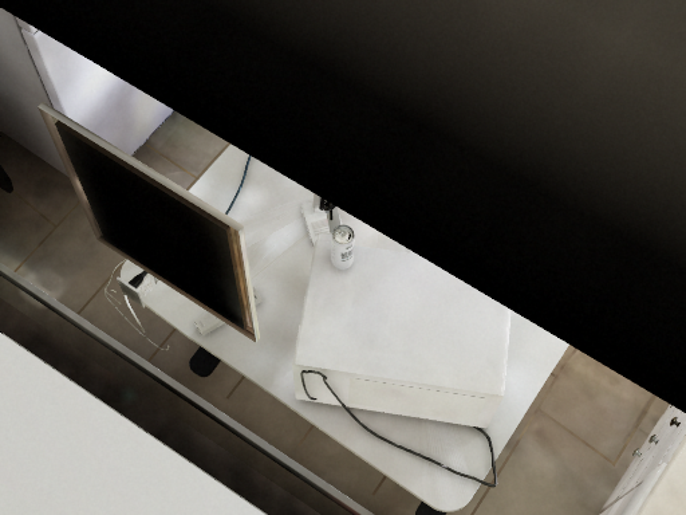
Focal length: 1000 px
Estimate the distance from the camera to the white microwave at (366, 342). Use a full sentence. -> Relative to the camera, the white microwave at (366, 342) sits at a depth of 2.52 m.
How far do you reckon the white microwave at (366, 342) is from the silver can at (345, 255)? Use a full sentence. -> The 3D distance between the white microwave at (366, 342) and the silver can at (345, 255) comes to 0.23 m.
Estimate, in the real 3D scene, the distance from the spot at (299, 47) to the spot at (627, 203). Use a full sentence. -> Going straight from the spot at (299, 47) to the spot at (627, 203) covers 0.38 m.
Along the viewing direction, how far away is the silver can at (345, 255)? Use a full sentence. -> The distance from the camera to the silver can at (345, 255) is 2.52 m.
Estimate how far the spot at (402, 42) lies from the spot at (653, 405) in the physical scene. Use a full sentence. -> From the spot at (653, 405) to the spot at (402, 42) it is 2.79 m.
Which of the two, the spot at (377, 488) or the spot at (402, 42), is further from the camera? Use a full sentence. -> Of the spot at (377, 488) and the spot at (402, 42), the one farther from the camera is the spot at (377, 488).
